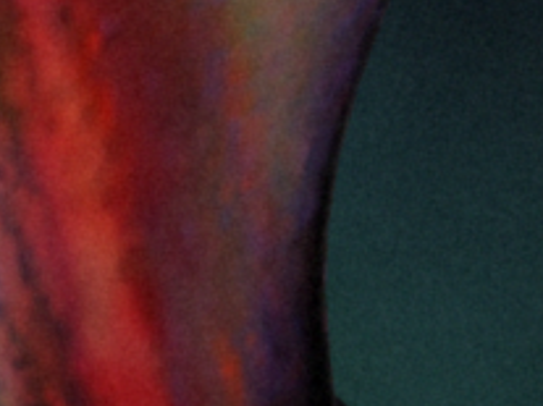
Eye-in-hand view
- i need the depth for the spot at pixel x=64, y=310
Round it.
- 9 cm
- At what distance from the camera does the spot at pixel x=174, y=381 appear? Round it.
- 9 cm
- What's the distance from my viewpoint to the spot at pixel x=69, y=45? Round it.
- 9 cm
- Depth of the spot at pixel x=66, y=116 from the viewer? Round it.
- 9 cm
